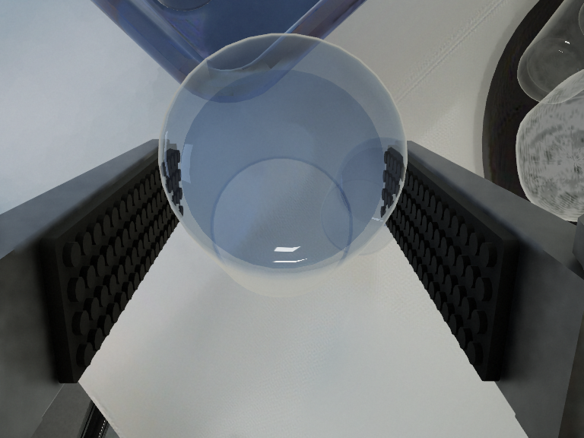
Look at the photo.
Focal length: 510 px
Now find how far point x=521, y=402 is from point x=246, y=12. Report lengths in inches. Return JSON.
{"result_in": 17.0}
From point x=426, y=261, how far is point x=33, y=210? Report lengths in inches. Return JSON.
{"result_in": 2.5}
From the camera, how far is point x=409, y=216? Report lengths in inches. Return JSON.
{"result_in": 4.3}
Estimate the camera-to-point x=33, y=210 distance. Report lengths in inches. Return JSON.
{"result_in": 2.7}
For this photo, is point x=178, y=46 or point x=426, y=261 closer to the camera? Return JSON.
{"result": "point x=426, y=261"}
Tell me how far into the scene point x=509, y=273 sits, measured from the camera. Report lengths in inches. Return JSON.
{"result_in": 2.5}
